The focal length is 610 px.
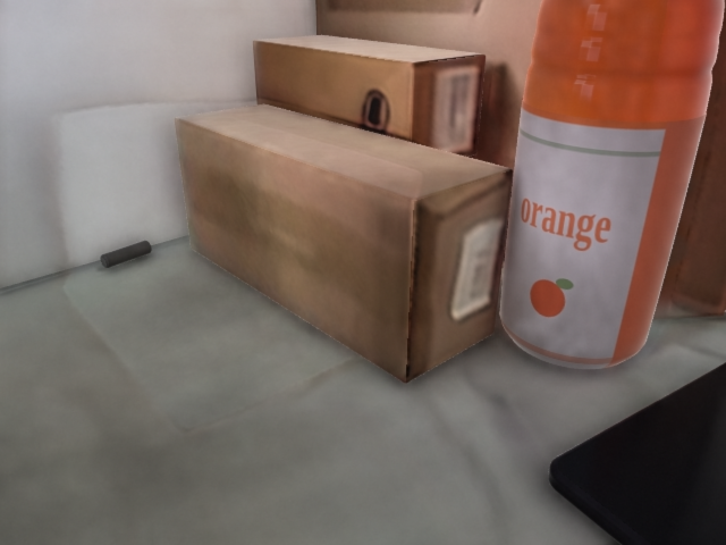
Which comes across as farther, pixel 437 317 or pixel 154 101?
pixel 154 101

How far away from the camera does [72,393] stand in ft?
1.125

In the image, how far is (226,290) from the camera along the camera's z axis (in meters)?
0.455

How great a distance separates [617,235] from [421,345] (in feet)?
0.394

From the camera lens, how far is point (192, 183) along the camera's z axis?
1.568 feet

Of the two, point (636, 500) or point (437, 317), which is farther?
point (437, 317)

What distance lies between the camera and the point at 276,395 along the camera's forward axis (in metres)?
0.342

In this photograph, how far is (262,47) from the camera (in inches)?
19.79

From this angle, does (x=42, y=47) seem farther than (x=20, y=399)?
Yes

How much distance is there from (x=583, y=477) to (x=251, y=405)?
0.565 feet

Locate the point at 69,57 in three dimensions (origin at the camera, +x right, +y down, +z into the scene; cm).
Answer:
(-21.6, -15.8, 44.9)

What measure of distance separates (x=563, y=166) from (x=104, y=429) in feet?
0.897

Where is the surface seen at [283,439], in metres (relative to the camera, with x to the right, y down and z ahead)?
(-0.041, 0.085, 0.310)

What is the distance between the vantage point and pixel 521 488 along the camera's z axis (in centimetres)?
28.1

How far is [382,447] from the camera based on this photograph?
305 mm

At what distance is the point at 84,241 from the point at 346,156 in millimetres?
245

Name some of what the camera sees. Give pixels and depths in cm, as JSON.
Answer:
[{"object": "brown box", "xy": [362, 201], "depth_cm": 32.9}, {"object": "small black pen cap", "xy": [127, 254], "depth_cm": 49.1}]

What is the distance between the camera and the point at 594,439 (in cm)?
29.5
